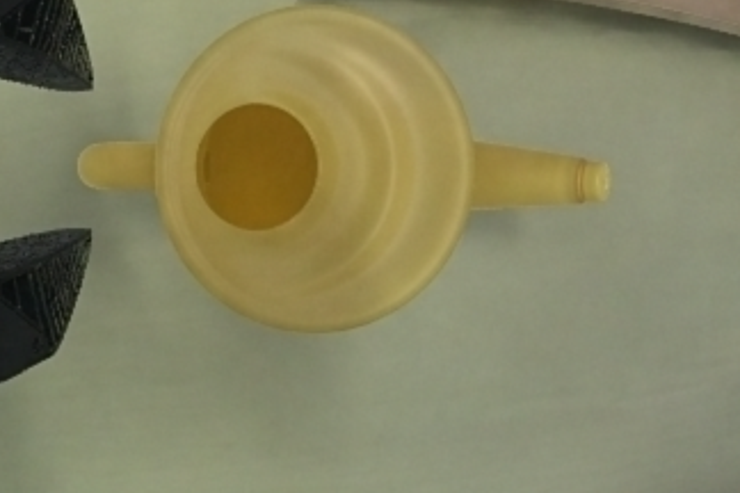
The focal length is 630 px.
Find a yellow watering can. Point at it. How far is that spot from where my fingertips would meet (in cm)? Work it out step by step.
Where the fingertips would meet: pixel (81, 159), depth ~ 19.1 cm
Yellow watering can: pixel (256, 170), depth ~ 29.1 cm
Forward = object depth - fingertip depth = 29.1 - 19.1 = 10.0 cm
Right of the fingertips ~ 4.7 cm
Down from the fingertips ~ -0.7 cm
Total distance = sqrt(forward**2 + right**2 + down**2) = sqrt(10.0**2 + 4.7**2 + (-0.7)**2) = 11.1 cm
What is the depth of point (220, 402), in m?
0.307
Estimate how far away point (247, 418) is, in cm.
30.9
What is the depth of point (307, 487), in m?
0.314
